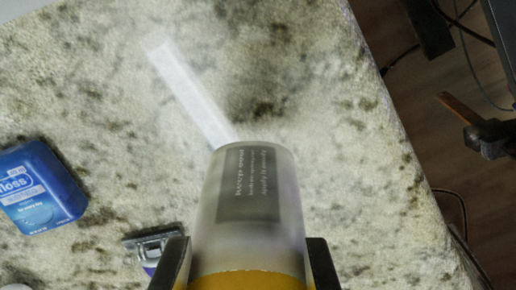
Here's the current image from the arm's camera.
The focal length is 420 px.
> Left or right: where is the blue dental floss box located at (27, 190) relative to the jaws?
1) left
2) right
1)
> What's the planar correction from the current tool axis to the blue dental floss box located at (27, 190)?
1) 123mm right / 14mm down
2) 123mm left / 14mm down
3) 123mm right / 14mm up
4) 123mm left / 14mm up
2)
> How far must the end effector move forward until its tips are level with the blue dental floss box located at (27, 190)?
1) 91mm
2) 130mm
1)
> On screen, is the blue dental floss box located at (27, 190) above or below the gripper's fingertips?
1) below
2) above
2)
